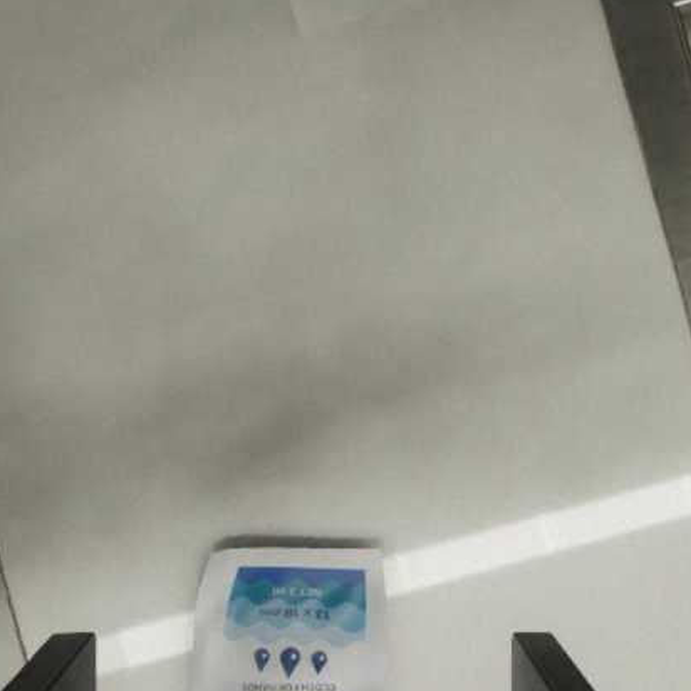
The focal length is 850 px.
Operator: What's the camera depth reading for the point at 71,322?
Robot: 21.3 centimeters
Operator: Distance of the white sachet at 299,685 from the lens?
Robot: 20.9 centimeters
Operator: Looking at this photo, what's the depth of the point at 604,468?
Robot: 21.3 centimeters
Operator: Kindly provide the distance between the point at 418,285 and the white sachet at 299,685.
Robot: 10.2 centimeters
